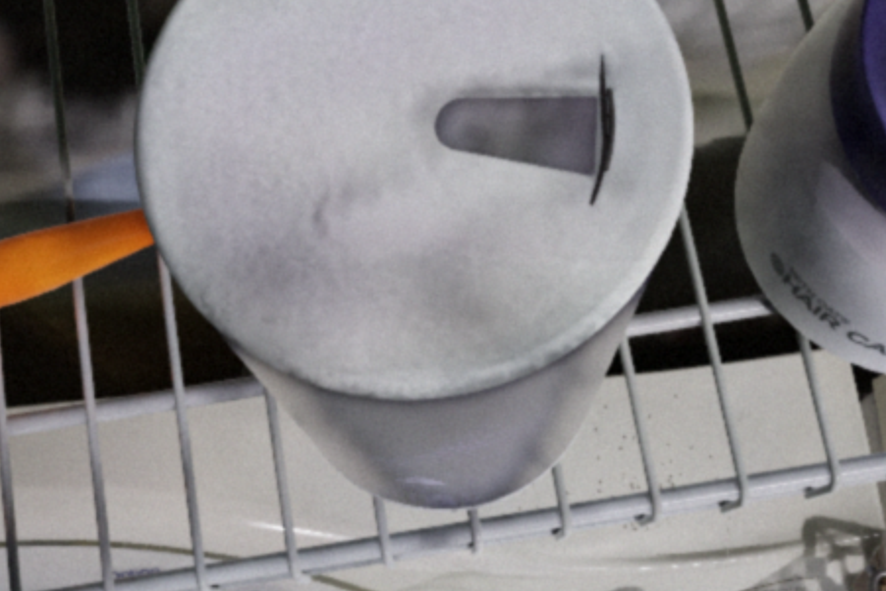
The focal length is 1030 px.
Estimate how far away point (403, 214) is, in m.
0.151
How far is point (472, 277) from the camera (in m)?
0.149
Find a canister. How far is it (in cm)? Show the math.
Location: (456, 134)
Endpoints: (149, 56), (646, 286)
Apparent span = sqrt((646 - 149)^2 + (286 - 56)^2) = 548 px
True span ≈ 8.3 cm
Distance from the camera = focal length * true span / apparent span = 1030 * 8.3 / 548 = 15.6 cm
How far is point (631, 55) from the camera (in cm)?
15.5
